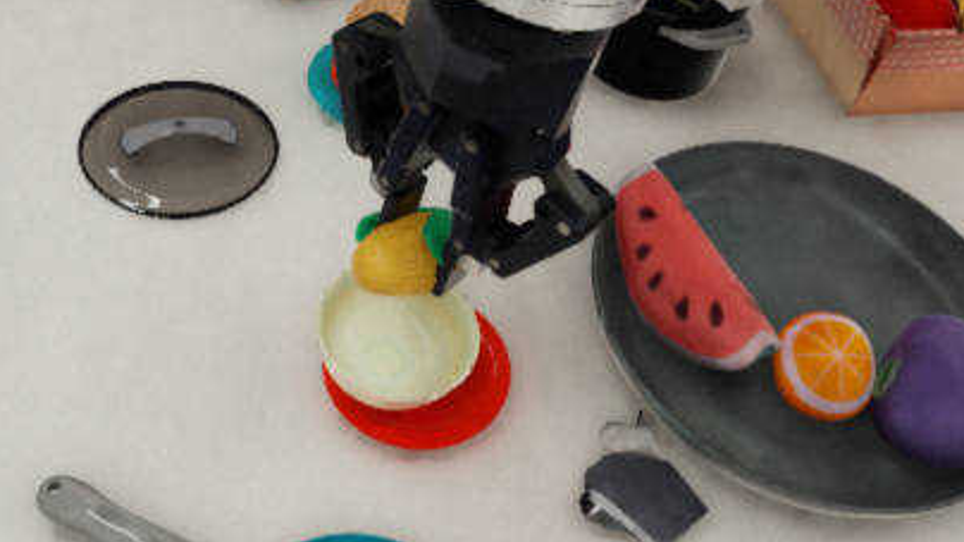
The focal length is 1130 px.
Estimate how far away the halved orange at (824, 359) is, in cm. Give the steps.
Physical size ≈ 5.5 cm
Opposite edges: (824, 313), (824, 419)
Size in the image = 419 − 313 = 106 px
Depth = focal length × physical size / size in the image = 1130 × 5.5 / 106 = 58.6 cm
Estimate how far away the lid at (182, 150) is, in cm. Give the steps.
Physical size ≈ 11.3 cm
Opposite edges: (76, 150), (279, 150)
Size in the image = 279 − 76 = 203 px
Depth = focal length × physical size / size in the image = 1130 × 11.3 / 203 = 62.9 cm
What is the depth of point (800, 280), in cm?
66.8
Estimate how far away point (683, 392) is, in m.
0.594
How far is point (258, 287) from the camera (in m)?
0.602
